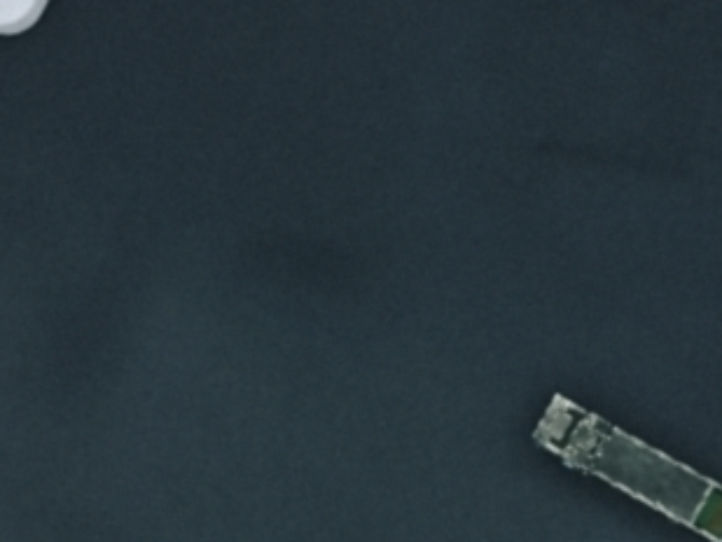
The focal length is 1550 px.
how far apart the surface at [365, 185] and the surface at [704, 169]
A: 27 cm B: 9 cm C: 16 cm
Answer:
B: 9 cm
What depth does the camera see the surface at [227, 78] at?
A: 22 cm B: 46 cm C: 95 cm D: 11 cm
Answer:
B: 46 cm
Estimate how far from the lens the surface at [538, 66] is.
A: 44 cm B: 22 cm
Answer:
A: 44 cm
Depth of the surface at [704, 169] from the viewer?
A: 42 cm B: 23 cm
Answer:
A: 42 cm
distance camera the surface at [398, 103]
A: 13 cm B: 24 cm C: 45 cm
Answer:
C: 45 cm
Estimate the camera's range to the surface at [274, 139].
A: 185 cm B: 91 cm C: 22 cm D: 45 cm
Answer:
D: 45 cm
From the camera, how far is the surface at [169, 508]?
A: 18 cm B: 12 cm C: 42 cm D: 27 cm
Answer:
C: 42 cm
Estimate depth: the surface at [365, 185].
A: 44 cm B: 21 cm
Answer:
A: 44 cm
